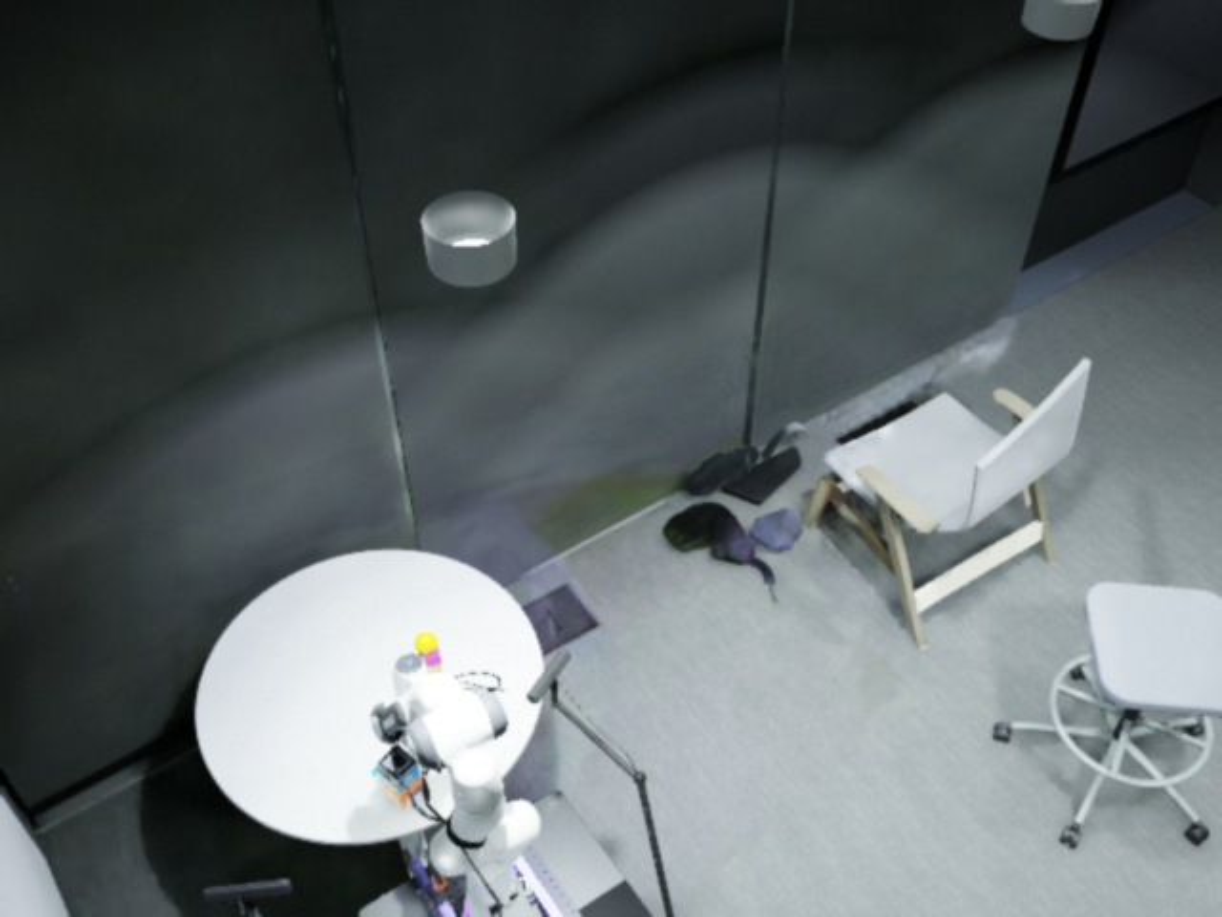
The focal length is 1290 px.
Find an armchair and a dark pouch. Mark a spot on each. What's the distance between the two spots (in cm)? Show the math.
Armchair: at (902, 499), depth ≈ 448.6 cm
Dark pouch: at (699, 535), depth ≈ 497.3 cm
Offset across the image ≈ 69.0 cm
Depth offset = 497.3 - 448.6 = 48.7 cm
Distance = √(offset across the image² + depth offset²) = √(69.0² + 48.7²) = 84.5 cm
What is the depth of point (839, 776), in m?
4.340
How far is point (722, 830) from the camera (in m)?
4.206
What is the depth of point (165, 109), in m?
2.947
